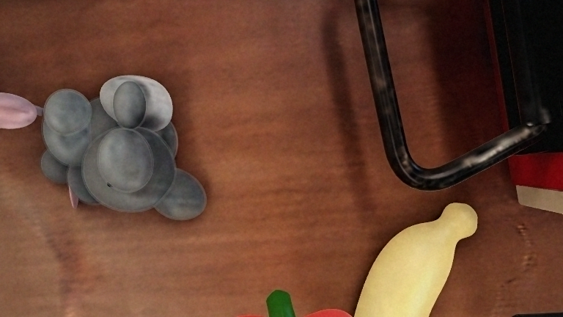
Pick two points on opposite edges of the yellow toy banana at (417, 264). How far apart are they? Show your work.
Real span ≈ 2.7 cm
Edges: (385, 246), (446, 280)
Apparent span = √((446 − 385)² + (280 − 246)²) = 70 px
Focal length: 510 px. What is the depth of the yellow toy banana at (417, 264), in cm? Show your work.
Distance from the camera = focal length × real span / apparent span = 510 × 2.7 / 70 = 19.7 cm
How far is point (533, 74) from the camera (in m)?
0.175
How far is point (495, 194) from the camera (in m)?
0.223
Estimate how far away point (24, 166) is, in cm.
21.6
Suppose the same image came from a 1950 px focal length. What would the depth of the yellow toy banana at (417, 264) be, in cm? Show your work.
Distance from the camera = focal length × real span / apparent span = 1950 × 2.7 / 70 = 75.2 cm
